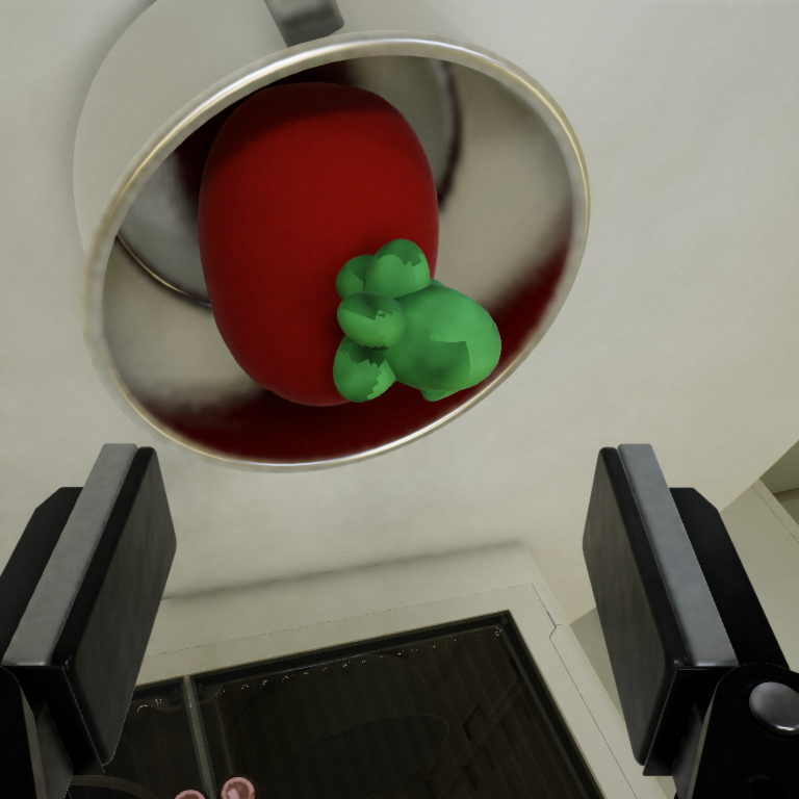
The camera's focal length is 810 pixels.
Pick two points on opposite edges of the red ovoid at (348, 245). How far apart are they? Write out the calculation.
Actual size ≈ 7.4 cm
Edges: (210, 302), (437, 209)
Apparent size = √((437 - 210)² + (302 - 209)²) = 245 px
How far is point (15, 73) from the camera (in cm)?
22.8
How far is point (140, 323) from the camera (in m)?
0.266
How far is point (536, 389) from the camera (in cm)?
42.5
